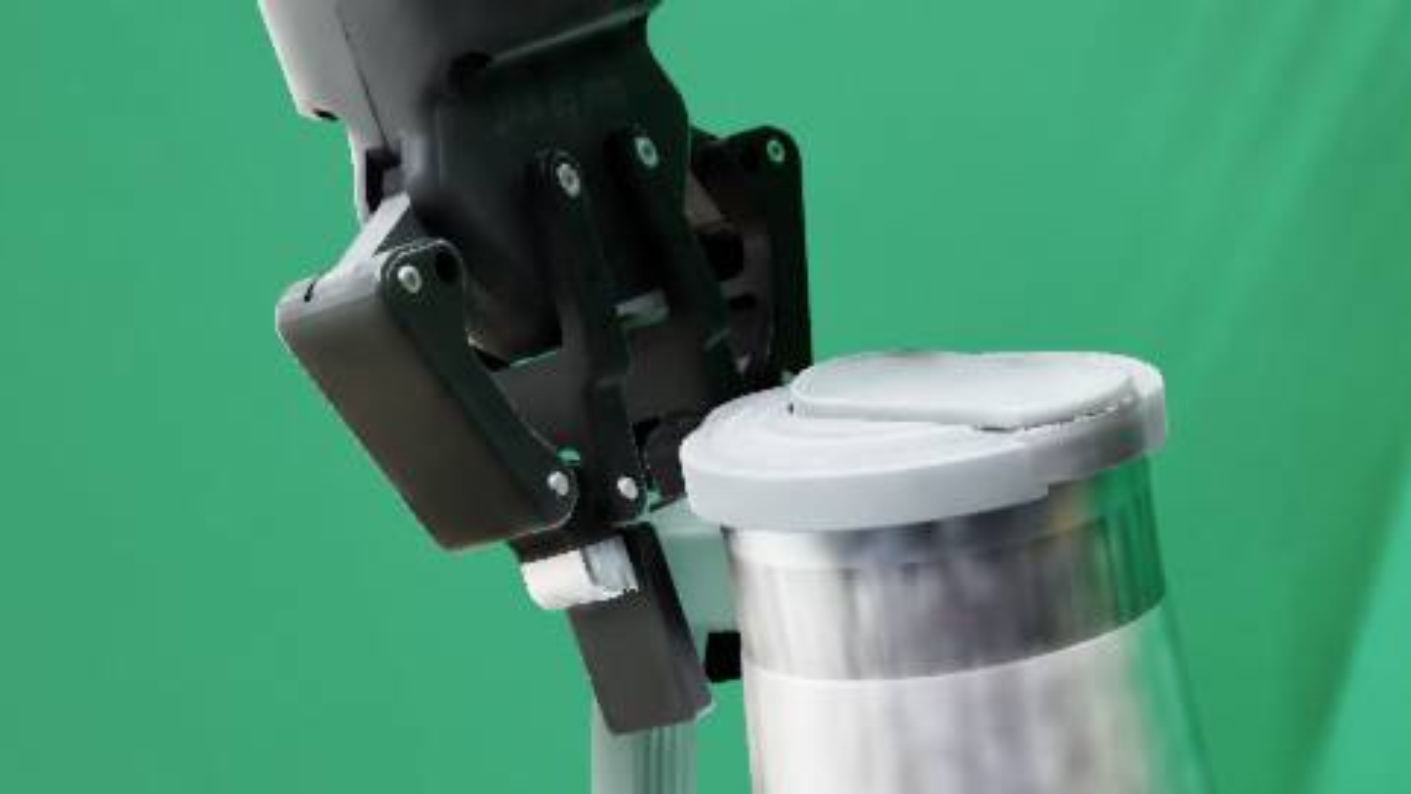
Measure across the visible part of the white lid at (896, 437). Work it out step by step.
Physical span ≈ 8.5 cm
Opposite edges: (682, 459), (1164, 411)
Span in the image = √((1164 − 682)² + (459 − 411)²) = 484 px
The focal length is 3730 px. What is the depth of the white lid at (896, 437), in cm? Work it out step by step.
Distance = focal length × physical span / span in the image = 3730 × 8.5 / 484 = 65.5 cm
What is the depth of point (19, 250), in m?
1.09
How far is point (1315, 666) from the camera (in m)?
0.93
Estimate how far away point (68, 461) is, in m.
1.11
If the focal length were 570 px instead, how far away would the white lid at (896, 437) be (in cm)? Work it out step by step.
Distance = focal length × physical span / span in the image = 570 × 8.5 / 484 = 10.0 cm
